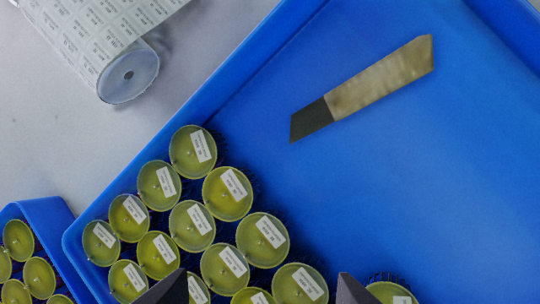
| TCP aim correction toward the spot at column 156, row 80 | Left 3 inches, up 1 inch |
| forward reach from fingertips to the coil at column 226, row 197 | 4 inches |
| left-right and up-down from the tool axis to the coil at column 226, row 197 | Left 1 inch, down 1 inch |
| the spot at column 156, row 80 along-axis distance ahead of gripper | 7 inches |
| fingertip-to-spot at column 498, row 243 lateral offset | Right 5 inches |
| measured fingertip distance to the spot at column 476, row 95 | 7 inches |
